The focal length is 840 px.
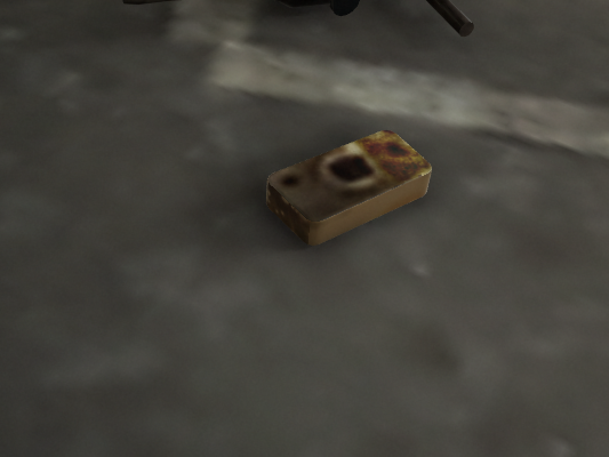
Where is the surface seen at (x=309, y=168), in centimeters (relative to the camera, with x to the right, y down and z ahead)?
(0.1, -1.5, 20.8)

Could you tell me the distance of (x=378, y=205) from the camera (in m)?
0.206

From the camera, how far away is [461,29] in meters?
0.260

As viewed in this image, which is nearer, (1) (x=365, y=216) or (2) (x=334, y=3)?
(1) (x=365, y=216)

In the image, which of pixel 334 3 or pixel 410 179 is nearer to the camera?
pixel 410 179

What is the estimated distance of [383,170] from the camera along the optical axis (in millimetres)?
210

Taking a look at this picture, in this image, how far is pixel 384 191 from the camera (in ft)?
0.671

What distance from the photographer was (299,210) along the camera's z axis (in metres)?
0.198

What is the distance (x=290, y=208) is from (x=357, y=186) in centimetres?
1.8

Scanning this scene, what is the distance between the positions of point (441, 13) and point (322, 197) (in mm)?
98

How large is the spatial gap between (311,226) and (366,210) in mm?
16

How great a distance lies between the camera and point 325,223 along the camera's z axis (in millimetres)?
198

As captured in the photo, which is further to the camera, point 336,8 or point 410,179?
point 336,8

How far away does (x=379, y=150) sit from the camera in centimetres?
21.5

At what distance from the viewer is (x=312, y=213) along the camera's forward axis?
19.7 centimetres

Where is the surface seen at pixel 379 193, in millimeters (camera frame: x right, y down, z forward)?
(18, -9, 204)

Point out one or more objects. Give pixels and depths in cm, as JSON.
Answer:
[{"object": "small rectangular block", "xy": [320, 193], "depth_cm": 20.2}]
